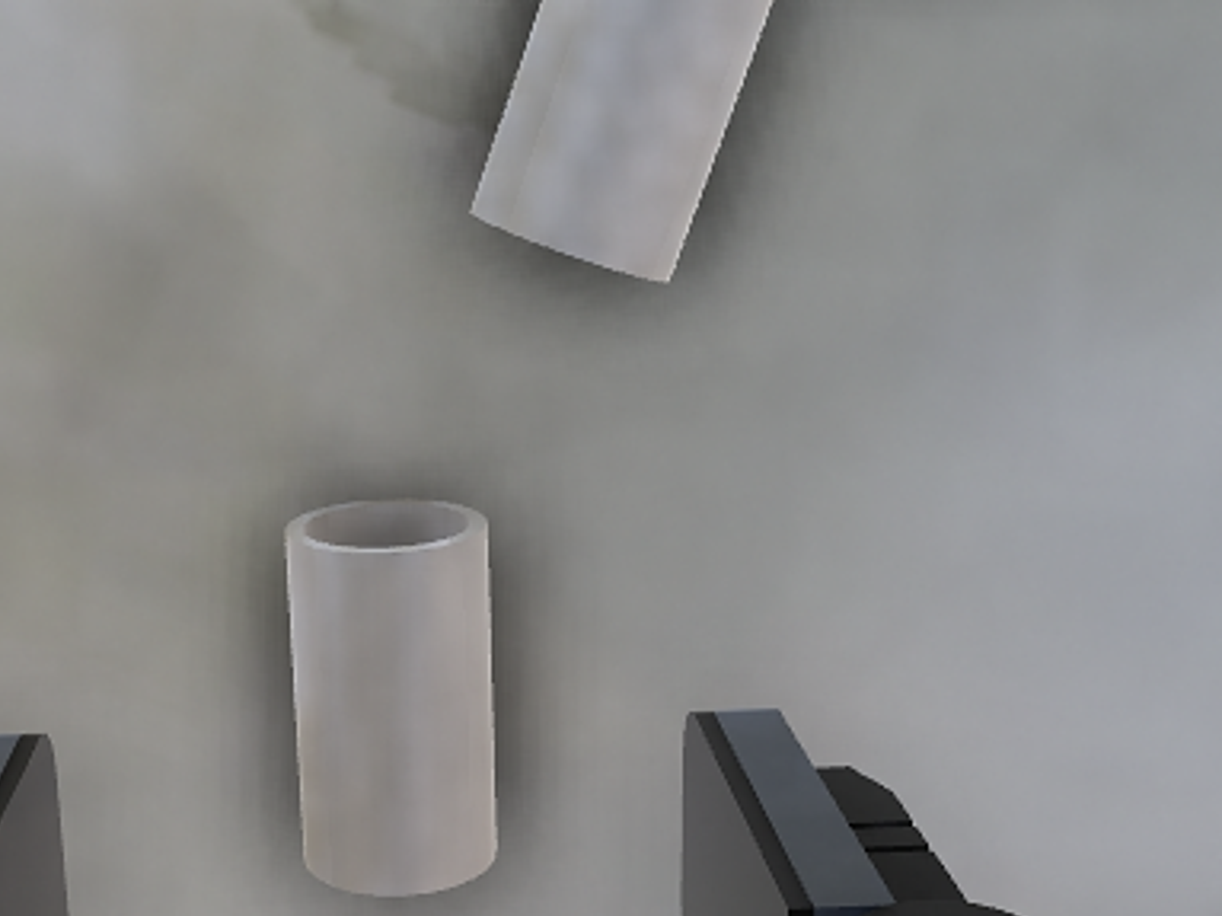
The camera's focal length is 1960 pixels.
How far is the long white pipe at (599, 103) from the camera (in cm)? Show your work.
Physical span ≈ 1.9 cm
Opposite edges: (517, 75), (721, 145)
Span in pixels = √((721 - 517)² + (145 - 75)²) = 216 px
Distance = focal length · physical span / span in pixels = 1960 · 1.9 / 216 = 17.2 cm
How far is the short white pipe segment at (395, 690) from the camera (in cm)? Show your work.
Physical span ≈ 3.9 cm
Opposite edges: (384, 501), (407, 896)
Span in pixels = √((407 - 384)² + (896 - 501)²) = 396 px
Distance = focal length · physical span / span in pixels = 1960 · 3.9 / 396 = 19.3 cm
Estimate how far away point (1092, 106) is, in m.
0.19
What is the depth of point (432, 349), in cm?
19.1
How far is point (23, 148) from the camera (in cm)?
18.3
